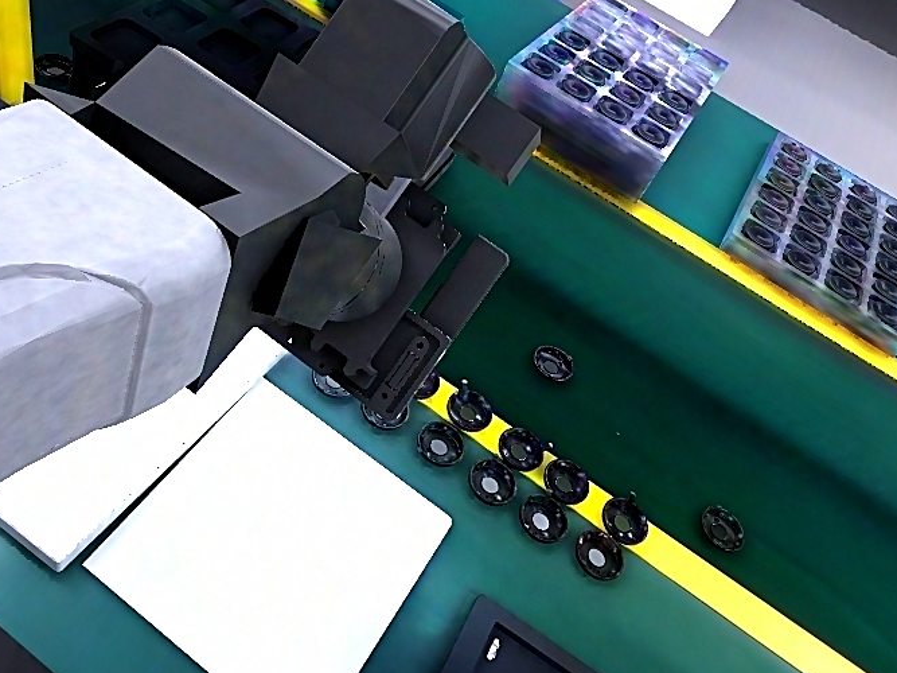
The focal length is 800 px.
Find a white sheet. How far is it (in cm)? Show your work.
Location: (266, 493)
Opposite edges: (193, 660), (368, 455)
Size in the image = sqrt((368 - 193)^2 + (660 - 455)^2) = 270 px
True size: about 20.0 cm
Distance from the camera = focal length * true size / size in the image = 800 * 20.0 / 270 = 59.3 cm
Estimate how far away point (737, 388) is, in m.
0.88
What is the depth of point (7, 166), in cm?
16.6
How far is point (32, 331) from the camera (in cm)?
14.6
